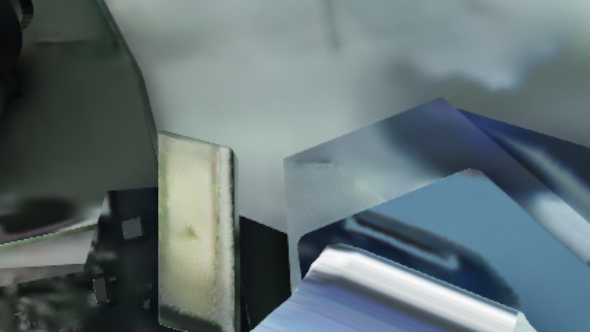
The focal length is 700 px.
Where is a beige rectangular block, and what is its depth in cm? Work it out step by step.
Position in the image: (204, 303)
Endpoints: (158, 236), (238, 236)
Span in the image = 238 − 158 = 80 px
Real span ≈ 2.9 cm
Distance = focal length × real span ÷ span in the image = 700 × 2.9 ÷ 80 = 25.4 cm
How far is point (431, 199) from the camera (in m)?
0.248
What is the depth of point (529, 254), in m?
0.243
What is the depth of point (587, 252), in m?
0.248
